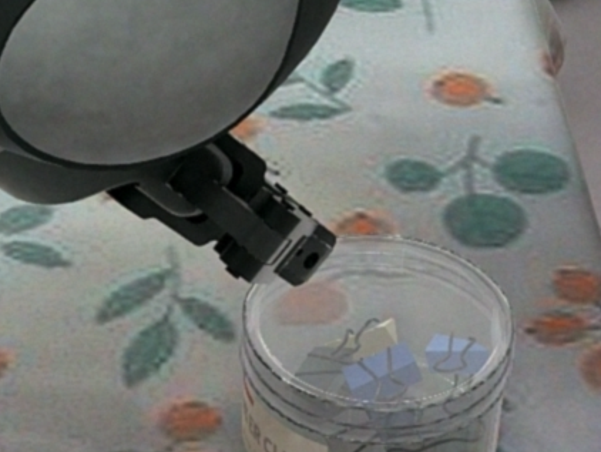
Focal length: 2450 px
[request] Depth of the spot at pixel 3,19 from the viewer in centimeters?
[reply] Roughly 49.6 centimetres.
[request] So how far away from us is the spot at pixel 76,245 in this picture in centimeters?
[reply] It's about 95.7 centimetres away.
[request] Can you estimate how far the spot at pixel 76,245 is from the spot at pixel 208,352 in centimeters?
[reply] roughly 8.1 centimetres
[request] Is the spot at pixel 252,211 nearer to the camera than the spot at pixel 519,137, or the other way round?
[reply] The spot at pixel 252,211, by the look of it.
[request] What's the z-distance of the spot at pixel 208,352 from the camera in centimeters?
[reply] The spot at pixel 208,352 sits about 91.1 centimetres away.
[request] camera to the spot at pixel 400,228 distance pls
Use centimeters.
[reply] The camera is 97.3 centimetres from the spot at pixel 400,228.
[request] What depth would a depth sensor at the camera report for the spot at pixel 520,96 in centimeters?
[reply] Depth: 104.7 centimetres.
